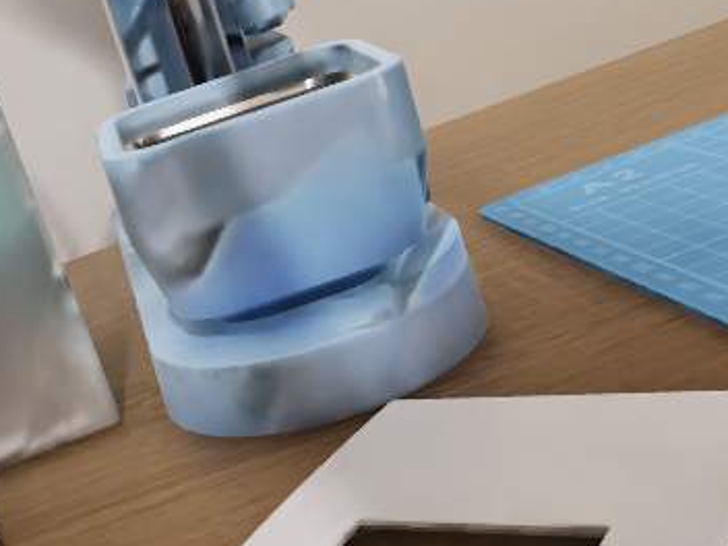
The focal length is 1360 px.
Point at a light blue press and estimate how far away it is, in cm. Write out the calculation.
Location: (278, 222)
Endpoints: (115, 207), (419, 121)
Span in pixels = sqrt((419 - 115)^2 + (207 - 121)^2) = 316 px
Physical span: about 7.1 cm
Distance from the camera = focal length * physical span / span in pixels = 1360 * 7.1 / 316 = 30.6 cm
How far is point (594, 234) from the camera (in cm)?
35.0
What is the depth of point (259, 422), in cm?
30.1
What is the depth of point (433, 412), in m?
0.273
